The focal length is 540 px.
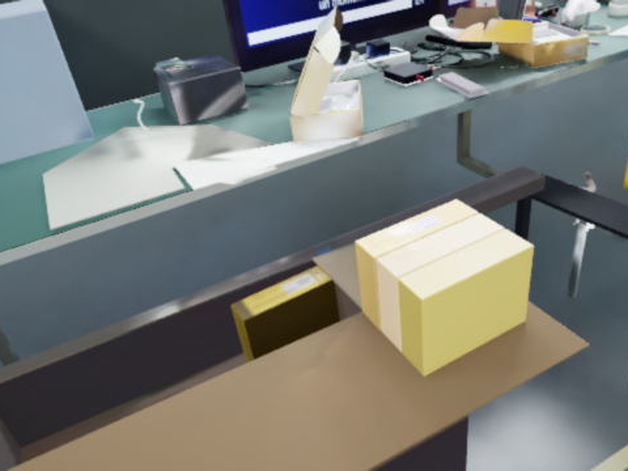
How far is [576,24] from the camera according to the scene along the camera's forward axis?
1.734m

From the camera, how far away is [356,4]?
1.620m

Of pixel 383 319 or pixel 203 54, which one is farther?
pixel 203 54

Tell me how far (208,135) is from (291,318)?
20.86 inches

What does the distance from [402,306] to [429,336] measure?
64mm

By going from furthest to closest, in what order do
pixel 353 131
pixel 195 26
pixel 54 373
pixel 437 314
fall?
1. pixel 195 26
2. pixel 353 131
3. pixel 54 373
4. pixel 437 314

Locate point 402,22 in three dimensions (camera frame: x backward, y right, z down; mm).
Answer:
(-1717, 285, -685)

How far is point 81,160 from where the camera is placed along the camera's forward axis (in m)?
1.325

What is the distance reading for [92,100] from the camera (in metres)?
1.663

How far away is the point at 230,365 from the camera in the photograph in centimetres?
120.3

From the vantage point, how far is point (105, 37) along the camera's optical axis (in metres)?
1.603

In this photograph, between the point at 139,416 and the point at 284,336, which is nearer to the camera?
the point at 139,416

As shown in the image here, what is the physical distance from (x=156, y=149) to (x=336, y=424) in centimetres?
82.1

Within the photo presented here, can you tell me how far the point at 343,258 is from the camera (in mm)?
1194

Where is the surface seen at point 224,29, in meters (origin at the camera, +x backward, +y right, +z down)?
(-1.742, -0.289, -0.666)

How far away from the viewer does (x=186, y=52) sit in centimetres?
172.3

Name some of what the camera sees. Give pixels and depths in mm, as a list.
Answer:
- yellow box [471,296]: 843 mm
- white flat sheet [131,155]: 1313 mm
- open cardboard box [527,51]: 1489 mm
- grey remote control [474,89]: 1352 mm

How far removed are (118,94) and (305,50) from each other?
0.601 metres
